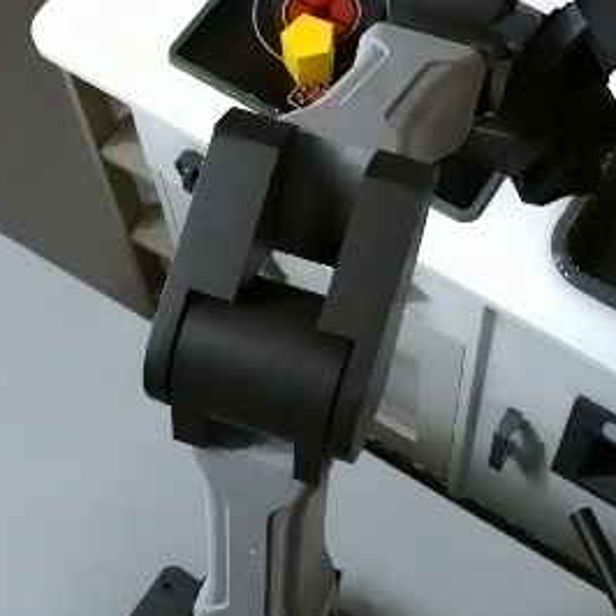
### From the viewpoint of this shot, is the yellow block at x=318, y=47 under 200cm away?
yes

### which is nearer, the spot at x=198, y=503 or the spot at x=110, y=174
the spot at x=198, y=503

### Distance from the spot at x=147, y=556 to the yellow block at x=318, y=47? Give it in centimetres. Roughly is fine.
approximately 39cm

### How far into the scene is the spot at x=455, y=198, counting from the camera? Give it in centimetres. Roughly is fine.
approximately 102cm

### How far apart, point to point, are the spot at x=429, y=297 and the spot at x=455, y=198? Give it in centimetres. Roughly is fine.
approximately 9cm

